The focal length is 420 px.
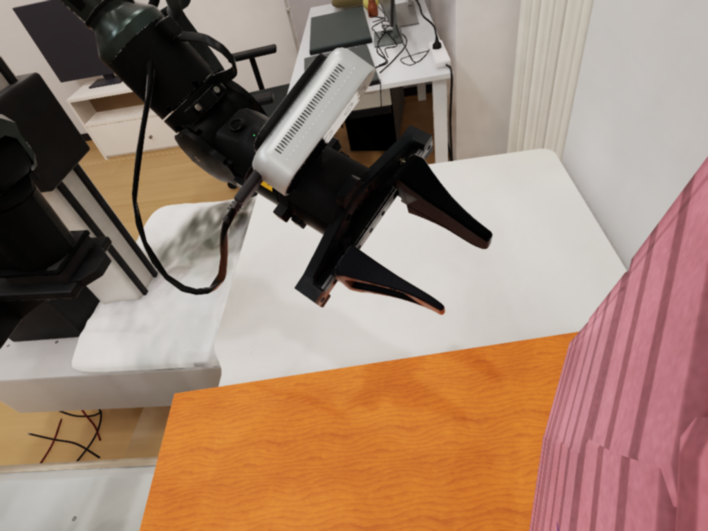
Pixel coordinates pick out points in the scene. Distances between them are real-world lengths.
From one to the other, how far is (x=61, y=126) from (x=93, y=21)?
0.762 m

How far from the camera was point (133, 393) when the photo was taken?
1.133 meters

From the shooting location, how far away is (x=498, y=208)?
2.467ft

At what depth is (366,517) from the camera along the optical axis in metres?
0.360

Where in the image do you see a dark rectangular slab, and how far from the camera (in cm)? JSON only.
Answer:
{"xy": [356, 29], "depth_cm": 189.8}

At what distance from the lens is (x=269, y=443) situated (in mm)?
420

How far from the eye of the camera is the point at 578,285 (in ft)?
1.992

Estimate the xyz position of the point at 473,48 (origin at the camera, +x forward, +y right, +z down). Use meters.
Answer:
(1.603, 0.453, -0.822)

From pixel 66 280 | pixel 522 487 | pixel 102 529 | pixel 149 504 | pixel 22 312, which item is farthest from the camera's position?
pixel 102 529

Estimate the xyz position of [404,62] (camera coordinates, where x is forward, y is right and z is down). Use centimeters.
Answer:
(160.5, 19.0, -76.8)

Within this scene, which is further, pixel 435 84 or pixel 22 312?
pixel 435 84

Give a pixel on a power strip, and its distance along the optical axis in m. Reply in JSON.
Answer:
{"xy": [441, 59], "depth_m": 1.497}

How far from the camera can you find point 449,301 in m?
0.627

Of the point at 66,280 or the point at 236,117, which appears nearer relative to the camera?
the point at 236,117

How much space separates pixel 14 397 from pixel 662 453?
153.0 cm

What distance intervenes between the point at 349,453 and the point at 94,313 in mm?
1037

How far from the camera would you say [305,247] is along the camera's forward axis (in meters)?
0.767

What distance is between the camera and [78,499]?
85.1 cm

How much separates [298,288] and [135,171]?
0.152 m
